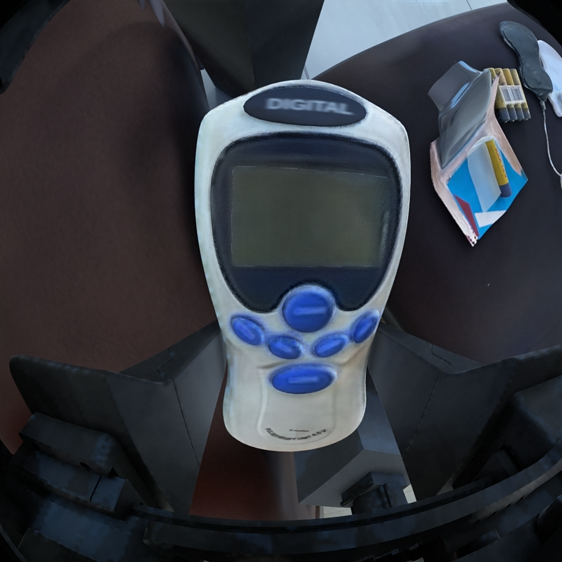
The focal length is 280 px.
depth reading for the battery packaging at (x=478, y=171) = 15 cm
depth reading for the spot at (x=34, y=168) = 18 cm
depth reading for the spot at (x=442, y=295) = 19 cm
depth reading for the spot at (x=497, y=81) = 10 cm
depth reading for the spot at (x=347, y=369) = 9 cm
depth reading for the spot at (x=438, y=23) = 13 cm
